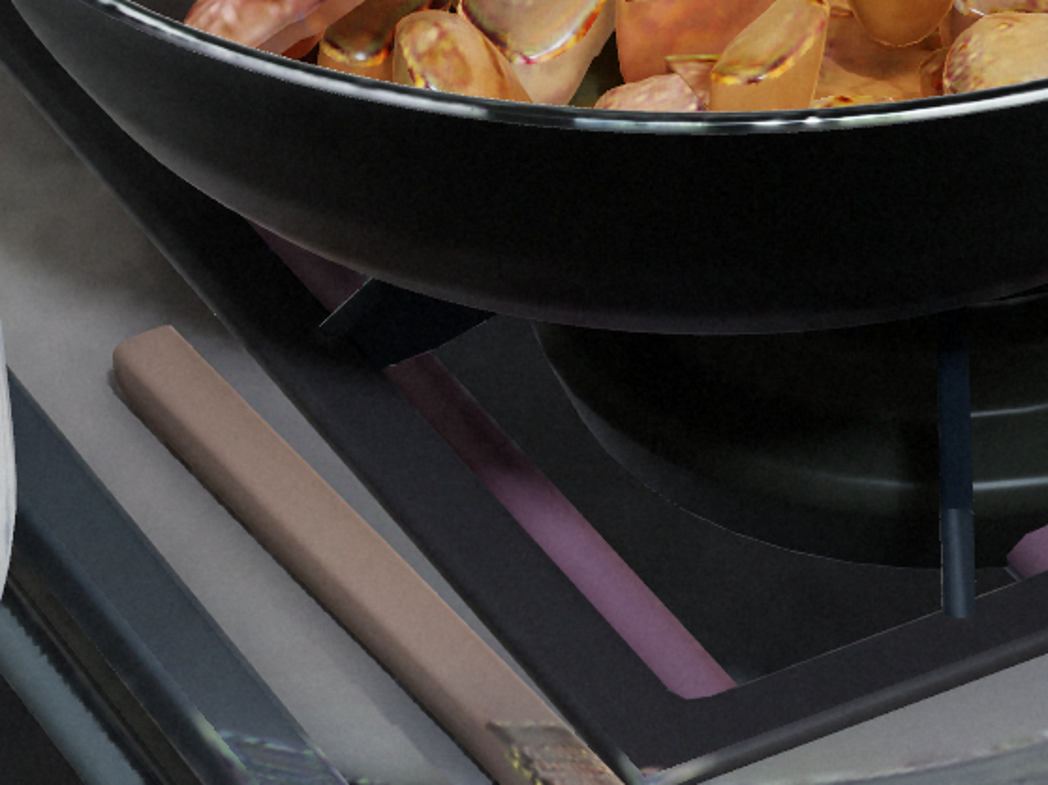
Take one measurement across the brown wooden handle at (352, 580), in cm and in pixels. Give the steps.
True size: about 1.6 cm
Opposite edges: (327, 606), (388, 546)
Apparent size = sqrt((388 - 327)^2 + (606 - 546)^2) = 86 px
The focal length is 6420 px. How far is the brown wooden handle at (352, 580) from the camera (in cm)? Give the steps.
Depth = focal length * true size / apparent size = 6420 * 1.6 / 86 = 119.4 cm
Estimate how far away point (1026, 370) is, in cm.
125.3
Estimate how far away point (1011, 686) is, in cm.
115.5
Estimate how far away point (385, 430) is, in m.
1.23
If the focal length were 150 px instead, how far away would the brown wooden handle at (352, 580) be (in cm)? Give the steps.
Depth = focal length * true size / apparent size = 150 * 1.6 / 86 = 2.8 cm
